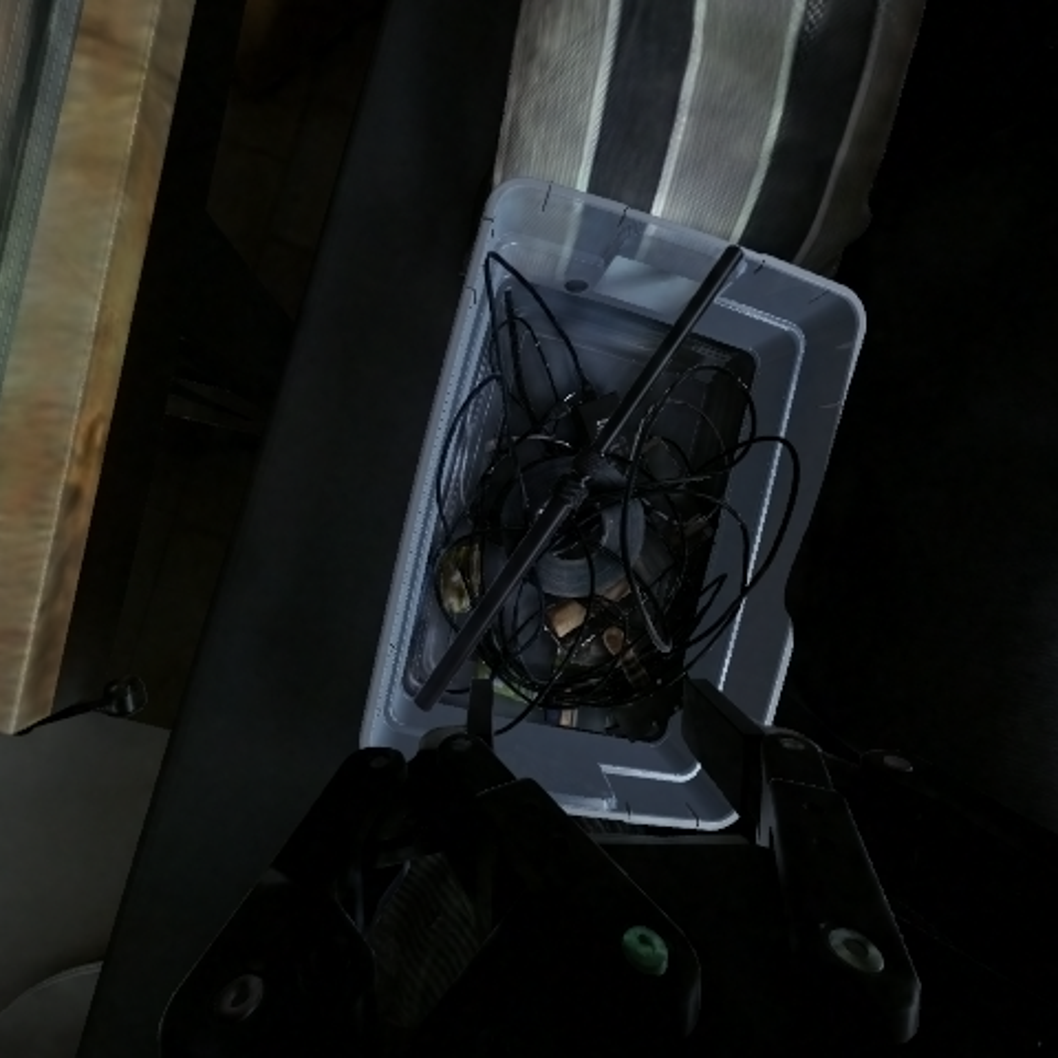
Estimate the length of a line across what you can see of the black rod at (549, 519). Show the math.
Actual size ≈ 55.6 cm
Endpoints: (423, 710), (734, 244)
Size in pixels = √((734 − 423)² + (710 − 244)²) = 560 px
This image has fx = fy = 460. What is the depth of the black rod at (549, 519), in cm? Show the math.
Distance from the camera = focal length × actual size ÷ size in pixels = 460 × 55.6 ÷ 560 = 45.7 cm
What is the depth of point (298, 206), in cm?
96.3
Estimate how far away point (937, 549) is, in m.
0.354
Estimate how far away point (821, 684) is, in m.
0.441
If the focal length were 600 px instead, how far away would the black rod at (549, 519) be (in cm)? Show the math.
Distance from the camera = focal length × actual size ÷ size in pixels = 600 × 55.6 ÷ 560 = 59.6 cm
